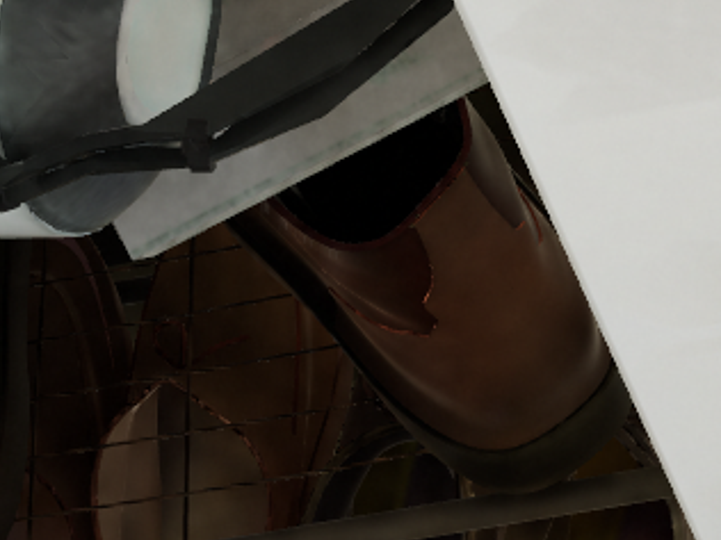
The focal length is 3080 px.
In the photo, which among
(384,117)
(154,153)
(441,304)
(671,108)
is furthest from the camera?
(441,304)

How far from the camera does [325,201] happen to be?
3.927 feet

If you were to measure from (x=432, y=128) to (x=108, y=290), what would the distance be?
1.101 feet

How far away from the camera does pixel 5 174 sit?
732mm

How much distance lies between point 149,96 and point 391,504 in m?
0.613

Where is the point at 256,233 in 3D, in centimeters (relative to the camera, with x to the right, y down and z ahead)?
(-4.0, -1.4, 120.0)

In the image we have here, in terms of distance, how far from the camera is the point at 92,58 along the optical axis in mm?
745

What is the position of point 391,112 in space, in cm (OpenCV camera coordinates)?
(0.9, -4.4, 85.7)

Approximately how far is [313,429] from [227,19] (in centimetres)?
54.8

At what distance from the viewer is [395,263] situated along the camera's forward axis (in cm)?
102.6

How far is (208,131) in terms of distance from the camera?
713 millimetres

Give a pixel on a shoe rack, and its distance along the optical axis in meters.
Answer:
(500,506), 1.145 meters

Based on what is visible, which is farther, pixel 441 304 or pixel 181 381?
pixel 181 381

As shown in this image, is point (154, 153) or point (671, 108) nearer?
point (671, 108)

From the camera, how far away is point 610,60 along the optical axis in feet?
2.061

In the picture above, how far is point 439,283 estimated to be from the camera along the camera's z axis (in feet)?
3.422

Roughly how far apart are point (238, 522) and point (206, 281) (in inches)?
4.60

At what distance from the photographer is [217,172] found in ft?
2.862
